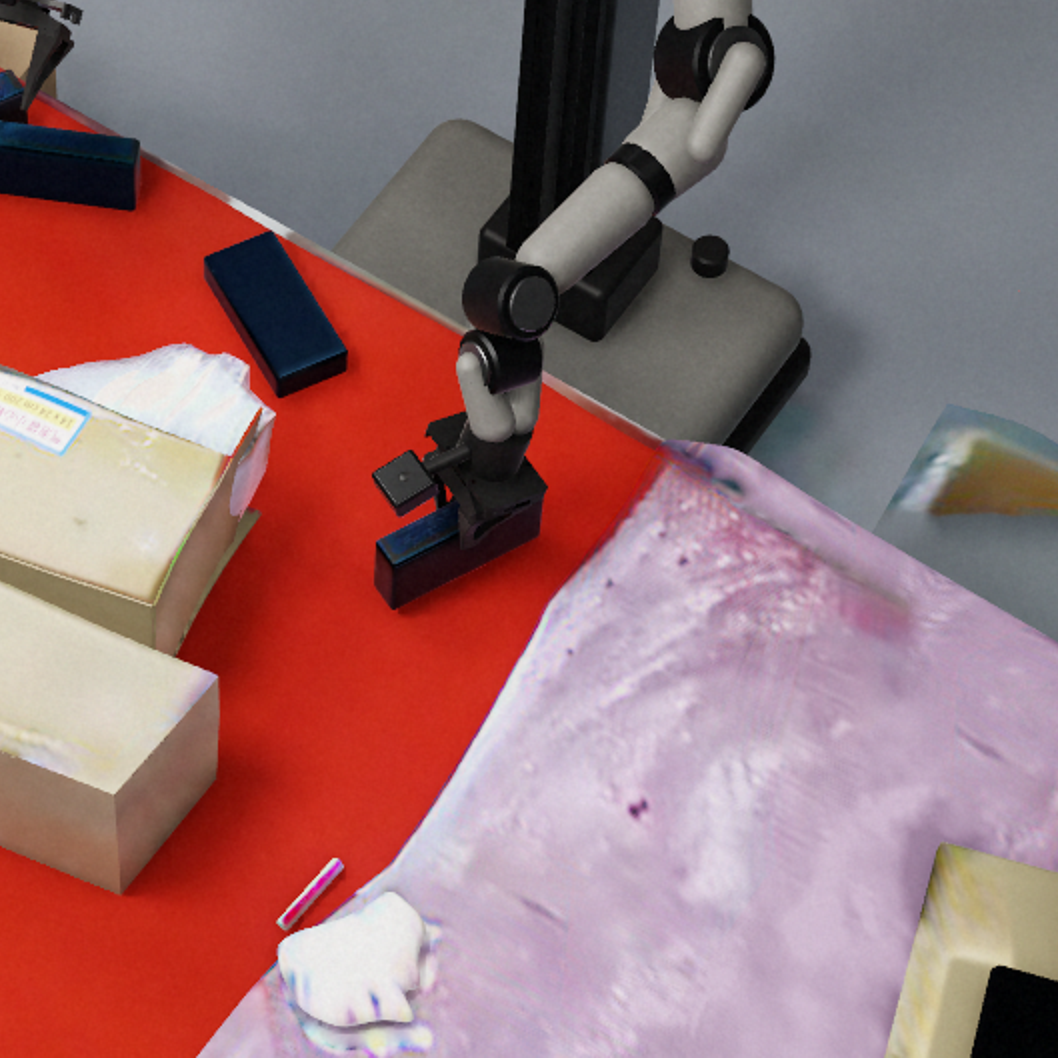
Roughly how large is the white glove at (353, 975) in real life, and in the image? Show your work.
True span ≈ 11.3 cm
Endpoints: (297, 1001), (419, 947)
Span in the image = √((419 − 297)² + (1001 − 947)²) = 133 px
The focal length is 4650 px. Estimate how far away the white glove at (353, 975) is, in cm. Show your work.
Depth = focal length × true span / span in the image = 4650 × 11.3 / 133 = 395.1 cm
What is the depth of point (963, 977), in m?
3.845
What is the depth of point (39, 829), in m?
3.861
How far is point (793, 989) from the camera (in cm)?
386.2
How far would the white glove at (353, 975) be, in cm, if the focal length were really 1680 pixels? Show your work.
Depth = focal length × true span / span in the image = 1680 × 11.3 / 133 = 142.7 cm
